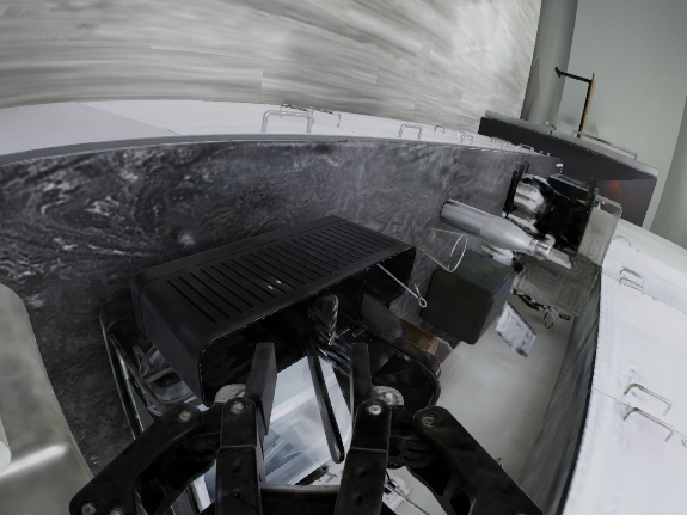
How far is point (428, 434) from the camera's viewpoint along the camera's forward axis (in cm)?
10.9

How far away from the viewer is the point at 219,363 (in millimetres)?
266

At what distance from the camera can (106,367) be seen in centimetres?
31.8

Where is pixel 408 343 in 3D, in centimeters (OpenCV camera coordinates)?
(7.1, 9.4, 40.0)

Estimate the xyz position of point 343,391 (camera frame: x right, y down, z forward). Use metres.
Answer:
(0.000, 0.087, 0.232)

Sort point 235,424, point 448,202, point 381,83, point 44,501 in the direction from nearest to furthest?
1. point 235,424
2. point 44,501
3. point 448,202
4. point 381,83

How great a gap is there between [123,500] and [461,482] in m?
0.098

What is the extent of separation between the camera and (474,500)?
85mm

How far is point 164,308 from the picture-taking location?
22.9cm

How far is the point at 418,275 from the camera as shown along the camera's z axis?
0.887 meters

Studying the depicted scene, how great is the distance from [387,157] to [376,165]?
1.15 inches

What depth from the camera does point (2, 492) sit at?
1.007ft

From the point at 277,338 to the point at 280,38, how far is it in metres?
1.335

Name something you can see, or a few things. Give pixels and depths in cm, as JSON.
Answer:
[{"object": "steel bottle", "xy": [465, 216], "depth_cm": 79.5}, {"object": "toaster", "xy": [455, 313], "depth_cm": 92.5}, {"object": "black utensil", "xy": [316, 373], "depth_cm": 26.6}]

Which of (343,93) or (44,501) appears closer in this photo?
(44,501)

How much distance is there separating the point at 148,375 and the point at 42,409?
0.357 meters

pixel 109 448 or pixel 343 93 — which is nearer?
pixel 109 448

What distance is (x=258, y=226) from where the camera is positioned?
0.418m
